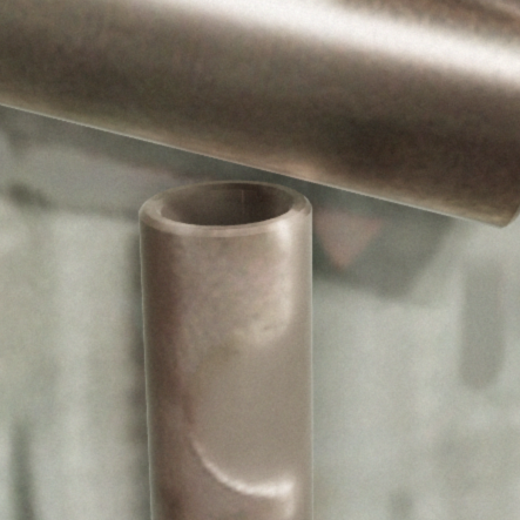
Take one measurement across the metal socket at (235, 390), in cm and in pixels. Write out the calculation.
Actual size: about 2.7 cm
Edges: (145, 390), (312, 390)
Size in pixels = 312 - 145 = 167 px
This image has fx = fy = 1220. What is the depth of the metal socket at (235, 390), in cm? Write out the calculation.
Distance from the camera = focal length * actual size / size in pixels = 1220 * 2.7 / 167 = 19.7 cm
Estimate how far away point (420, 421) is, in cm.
22.3
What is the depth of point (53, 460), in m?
0.226
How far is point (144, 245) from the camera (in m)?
0.192
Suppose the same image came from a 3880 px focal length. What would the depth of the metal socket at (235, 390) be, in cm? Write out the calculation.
Distance from the camera = focal length * actual size / size in pixels = 3880 * 2.7 / 167 = 62.7 cm
